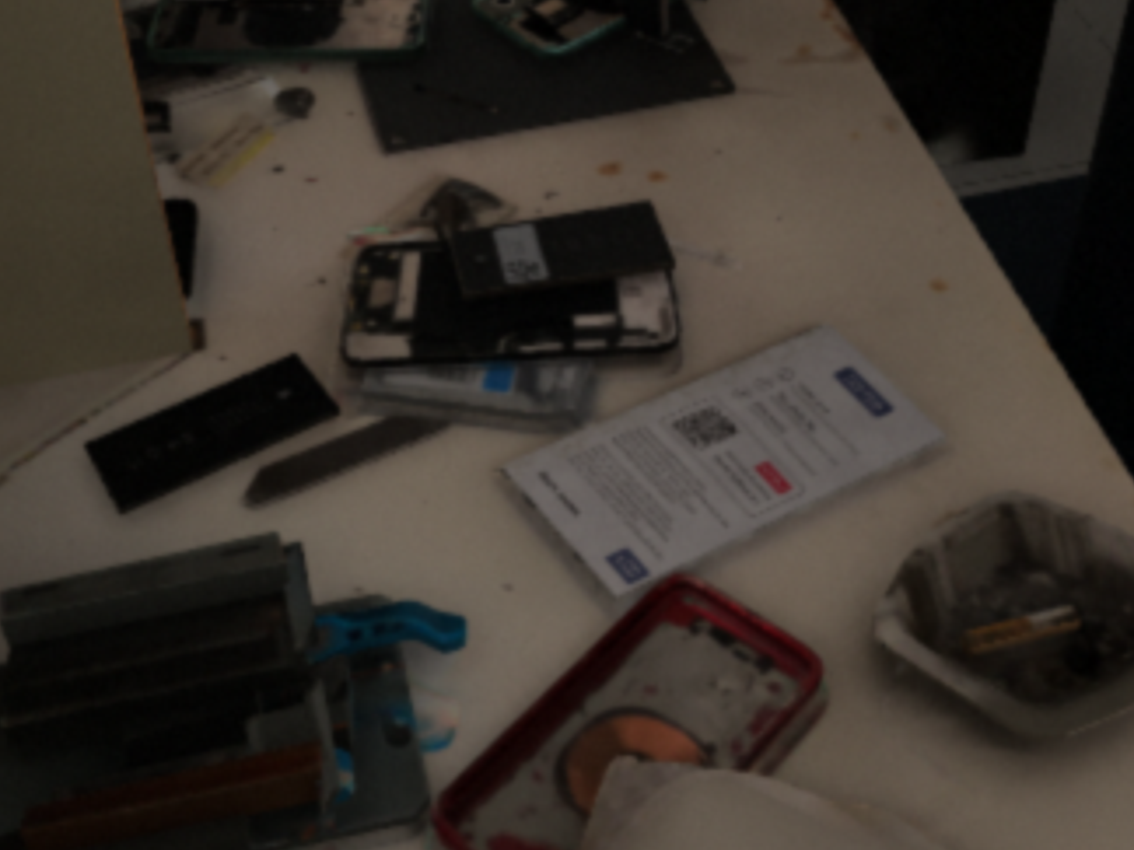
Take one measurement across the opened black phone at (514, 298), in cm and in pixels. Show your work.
Actual span ≈ 15.1 cm
Endpoints: (343, 307), (675, 290)
Span in the image = √((675 − 343)² + (307 − 290)²) = 332 px
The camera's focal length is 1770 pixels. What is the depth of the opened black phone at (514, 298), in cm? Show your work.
Depth = focal length × actual span / span in the image = 1770 × 15.1 / 332 = 80.5 cm
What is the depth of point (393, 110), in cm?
92.3
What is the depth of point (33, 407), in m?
0.777
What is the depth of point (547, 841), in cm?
61.1
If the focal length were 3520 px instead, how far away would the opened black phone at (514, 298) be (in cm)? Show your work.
Depth = focal length × actual span / span in the image = 3520 × 15.1 / 332 = 160.1 cm
